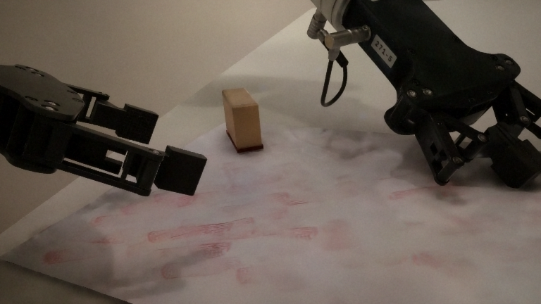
Comparing the point at (274, 238) with the tan rectangular block at pixel (241, 114), the nearer to the camera is the point at (274, 238).
Comparing the point at (287, 86) with the point at (492, 152), the nearer to the camera is the point at (492, 152).
Comparing the point at (524, 302) with the point at (366, 195), the nearer to the camera is the point at (524, 302).
